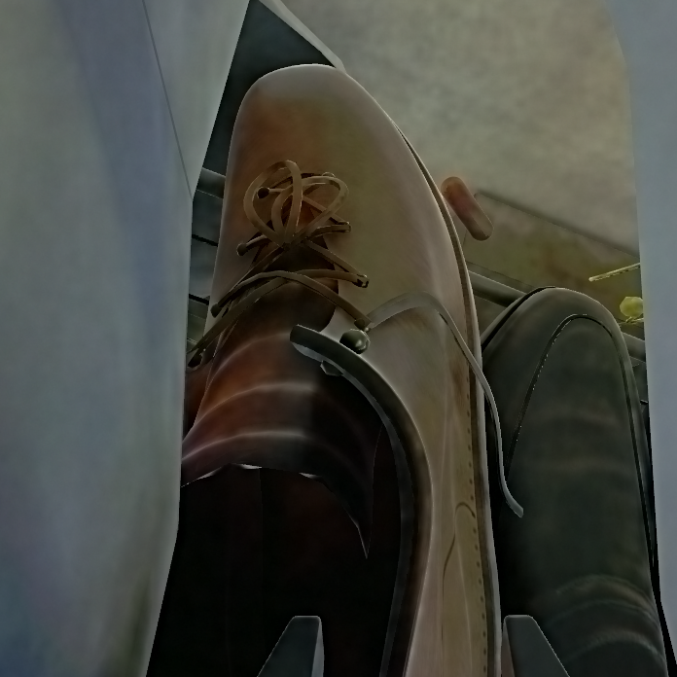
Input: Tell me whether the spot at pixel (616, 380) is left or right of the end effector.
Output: Right!
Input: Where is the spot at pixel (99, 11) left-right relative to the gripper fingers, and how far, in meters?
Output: Approximately 0.036 m to the left.
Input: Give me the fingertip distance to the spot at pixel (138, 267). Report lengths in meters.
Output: The spot at pixel (138, 267) is 0.066 m away.
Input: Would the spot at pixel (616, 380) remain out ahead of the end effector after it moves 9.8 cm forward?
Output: yep
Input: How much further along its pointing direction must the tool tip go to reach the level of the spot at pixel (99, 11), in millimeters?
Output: Around 19 mm forward.
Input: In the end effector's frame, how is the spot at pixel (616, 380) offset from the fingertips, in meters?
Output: Move 0.094 m to the right, 0.106 m down and 0.205 m forward.
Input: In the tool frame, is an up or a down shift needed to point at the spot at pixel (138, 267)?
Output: Move up.
